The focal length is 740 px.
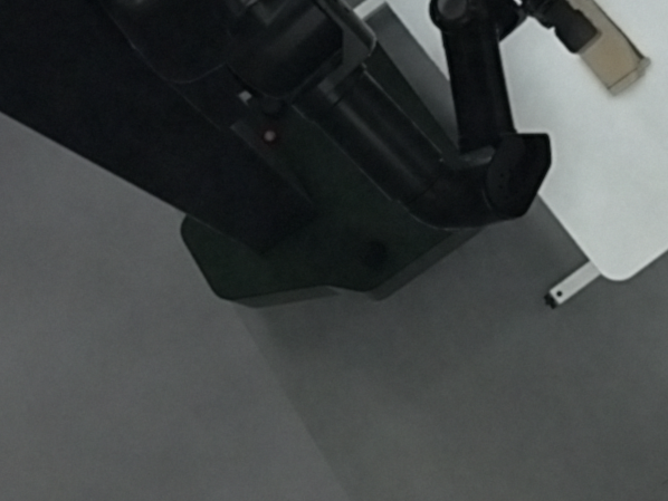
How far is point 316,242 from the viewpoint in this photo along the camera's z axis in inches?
71.84

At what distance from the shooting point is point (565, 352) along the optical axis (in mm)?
1937

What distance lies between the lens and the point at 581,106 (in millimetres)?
1262

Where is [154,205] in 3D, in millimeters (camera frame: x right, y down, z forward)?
(-522, -139, 2281)

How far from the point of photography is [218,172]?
4.431ft

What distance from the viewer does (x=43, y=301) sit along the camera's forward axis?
229.4cm

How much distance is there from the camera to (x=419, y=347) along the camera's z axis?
6.647ft

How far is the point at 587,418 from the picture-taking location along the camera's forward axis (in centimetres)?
189.5

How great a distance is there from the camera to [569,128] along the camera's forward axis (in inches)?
49.60

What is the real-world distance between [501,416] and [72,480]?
116.0 cm

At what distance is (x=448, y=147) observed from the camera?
179.2cm

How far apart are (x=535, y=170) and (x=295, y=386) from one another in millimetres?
1329

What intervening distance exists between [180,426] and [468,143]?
1465 millimetres

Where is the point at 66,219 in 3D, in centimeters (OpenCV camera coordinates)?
(-78.6, -10.2, 233.3)

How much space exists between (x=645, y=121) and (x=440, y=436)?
1057 millimetres

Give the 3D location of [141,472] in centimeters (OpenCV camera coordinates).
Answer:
(-49.9, 58.3, 212.9)
